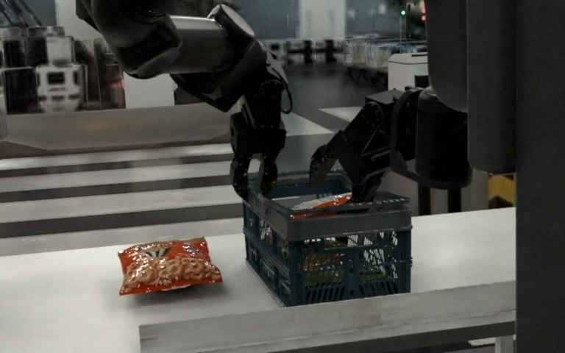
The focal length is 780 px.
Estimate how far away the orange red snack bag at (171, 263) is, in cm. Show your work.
Physical span ≈ 15.3 cm
Endpoints: (122, 270), (211, 259)
Span in the image = √((211 − 122)² + (270 − 259)²) = 90 px
Distance from the camera = focal length × physical span / span in the image = 780 × 15.3 / 90 = 132.6 cm
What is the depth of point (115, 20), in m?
0.81
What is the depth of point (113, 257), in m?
1.53
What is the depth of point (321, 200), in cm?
127.6
